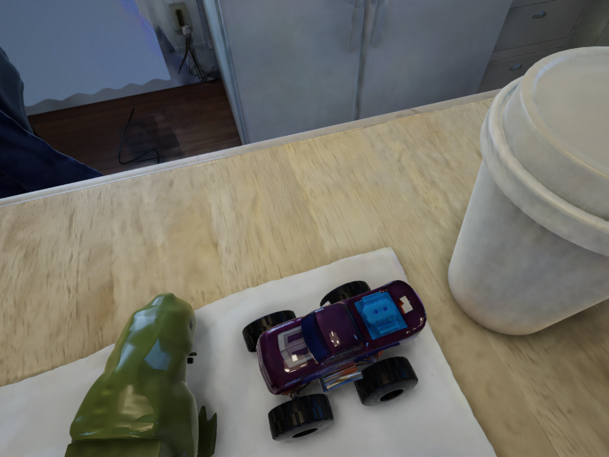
Which lies at the greater depth: the toy monster truck near x=285, y=348 or the point at x=311, y=91?
the point at x=311, y=91

Find which of the point at x=156, y=190 and the point at x=465, y=436 lies farther from the camera.
the point at x=156, y=190

Let me know the depth of the point at x=171, y=400. Roughly is fine.
~0.14 m

Which is nearest the camera out of the point at x=369, y=175 and the point at x=140, y=269?
the point at x=140, y=269

